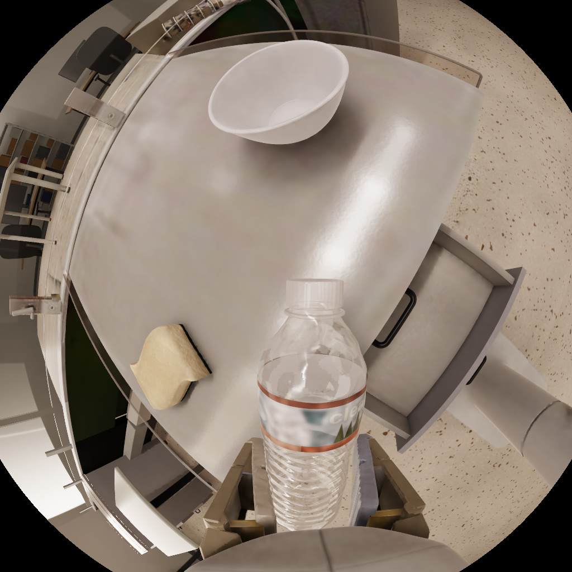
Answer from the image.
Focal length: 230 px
distance from camera to the yellow sponge near [161, 384]? Answer: Maybe 22.1 cm.
Is the water bottle near [331, 365] located more distant from the camera compared to the white bowl near [301, 106]? Answer: no
Of the two, the spot at [251, 124] and the black handle near [409, 307], which one is farther back? Answer: The black handle near [409, 307] sits farther back.
Tell me the distance from the viewpoint to the spot at [282, 252]. Answer: Looks like 20.4 cm.
Next: the spot at [270, 439] or the spot at [486, 452], which is closer to the camera? Answer: The nearer one is the spot at [270, 439].
how much behind the spot at [320, 422] is the spot at [258, 222] Answer: The spot at [258, 222] is 12.0 cm farther back.
How far away from the viewer does the spot at [503, 151] sit? Answer: About 64.9 cm.
